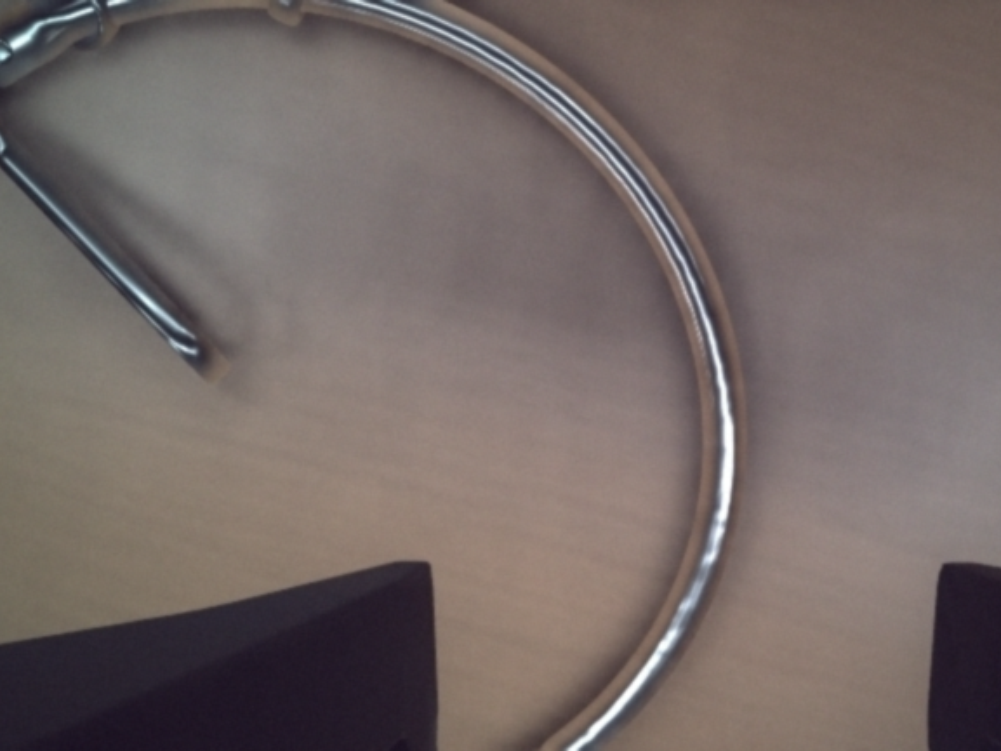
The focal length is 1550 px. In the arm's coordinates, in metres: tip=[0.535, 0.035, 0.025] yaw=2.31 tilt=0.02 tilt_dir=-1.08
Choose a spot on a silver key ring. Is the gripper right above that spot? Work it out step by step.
Silver key ring: pixel (450, 33)
Where the gripper would land: (672, 443)
Offset right in the picture ≈ -0.020 m
Offset up in the picture ≈ 0.039 m
Picture right, in the arm's axes = (cos(yaw), sin(yaw)) = (cos(2.31), sin(2.31)) = (-0.674, 0.739)
Picture up, in the arm's axes = (-sin(yaw), cos(yaw)) = (-0.739, -0.674)
Move = offset right × picture right + offset up × picture up = -0.020 × (-0.674, 0.739) + 0.039 × (-0.739, -0.674) = (-0.015, -0.041) m
New position = tip + move = (0.535, 0.035) + (-0.015, -0.041) = (0.520, -0.006) m
Distance to move = √((-0.015)² + (-0.041)²) = 0.044 m
Lined up (within 0.02 m)? 0.044 ≥ 0.02, so no
